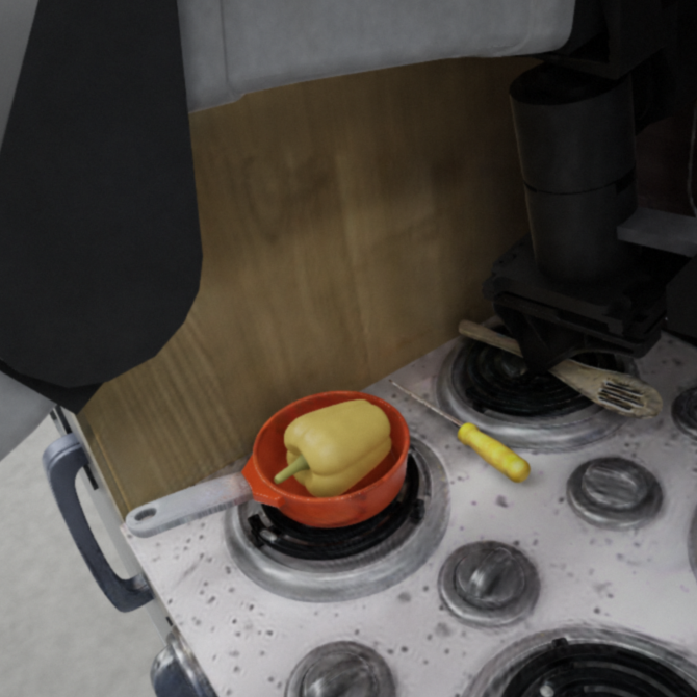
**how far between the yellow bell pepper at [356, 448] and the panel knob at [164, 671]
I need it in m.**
0.167 meters

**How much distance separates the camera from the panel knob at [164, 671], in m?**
0.443 meters

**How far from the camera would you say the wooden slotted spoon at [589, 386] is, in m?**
0.492 meters

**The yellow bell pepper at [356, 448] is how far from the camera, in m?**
0.431 meters

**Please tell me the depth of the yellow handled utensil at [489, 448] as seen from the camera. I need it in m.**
0.472 meters

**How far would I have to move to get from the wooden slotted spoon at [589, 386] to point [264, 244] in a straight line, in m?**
0.222 meters

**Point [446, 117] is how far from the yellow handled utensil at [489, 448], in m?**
0.210 meters

